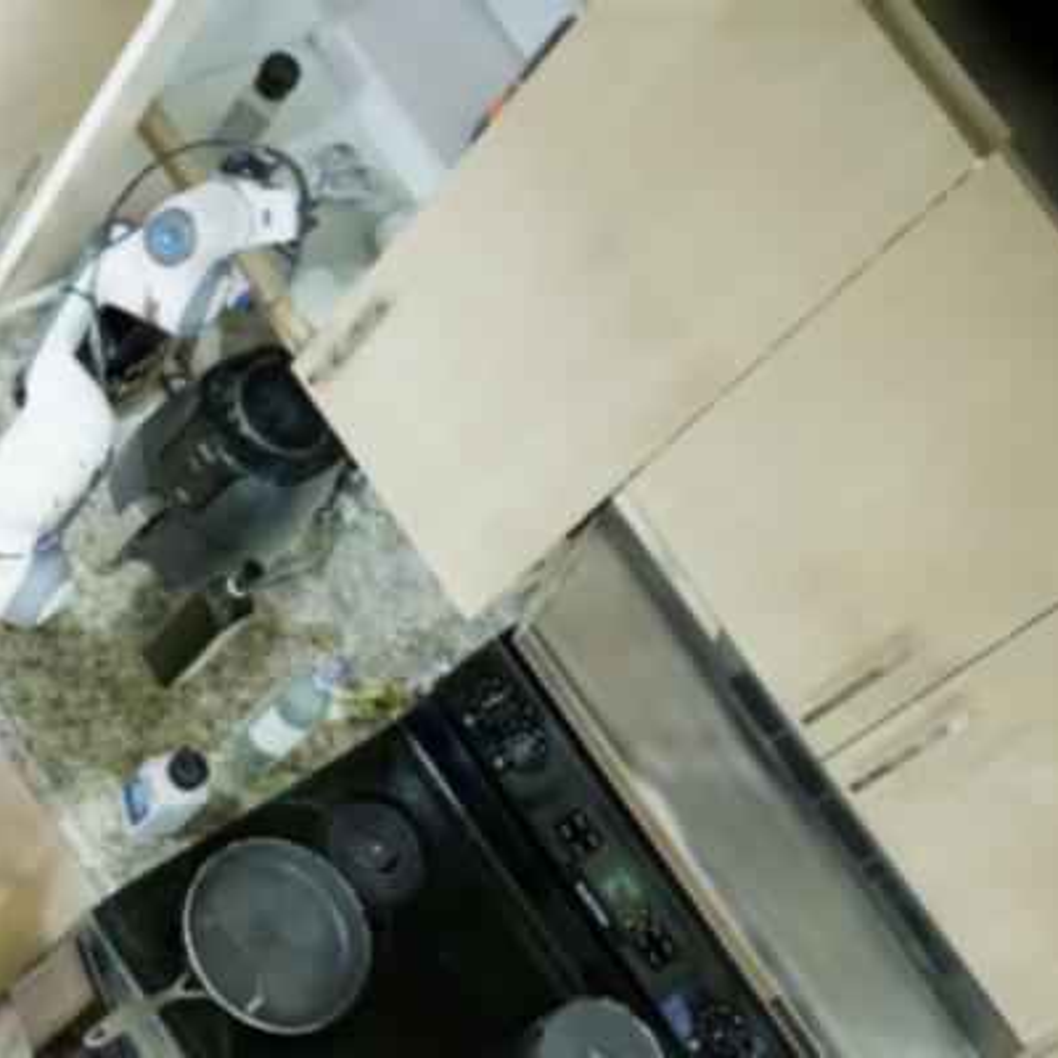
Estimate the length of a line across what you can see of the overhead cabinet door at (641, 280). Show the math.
Real span ≈ 41.0 cm
Opposite edges: (493, 119), (736, 383)
Apparent span = √((736 - 493)² + (383 - 119)²) = 359 px
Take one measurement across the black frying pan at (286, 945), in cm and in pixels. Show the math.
Real span ≈ 22.5 cm
Opposite edges: (218, 851), (228, 1012)
Apparent span = √((228 - 218)² + (1012 - 851)²) = 161 px
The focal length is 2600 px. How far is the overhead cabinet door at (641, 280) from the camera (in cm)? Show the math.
Distance from the camera = focal length · real span / apparent span = 2600 · 41.0 / 359 = 296.9 cm
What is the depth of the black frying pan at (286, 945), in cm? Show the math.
Distance from the camera = focal length · real span / apparent span = 2600 · 22.5 / 161 = 363.4 cm
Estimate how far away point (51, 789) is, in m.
3.606
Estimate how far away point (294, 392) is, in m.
3.669
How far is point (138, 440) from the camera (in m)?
3.745
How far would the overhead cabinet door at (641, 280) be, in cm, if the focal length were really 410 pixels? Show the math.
Distance from the camera = focal length · real span / apparent span = 410 · 41.0 / 359 = 46.8 cm
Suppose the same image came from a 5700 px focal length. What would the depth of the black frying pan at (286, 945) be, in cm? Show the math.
Distance from the camera = focal length · real span / apparent span = 5700 · 22.5 / 161 = 796.6 cm
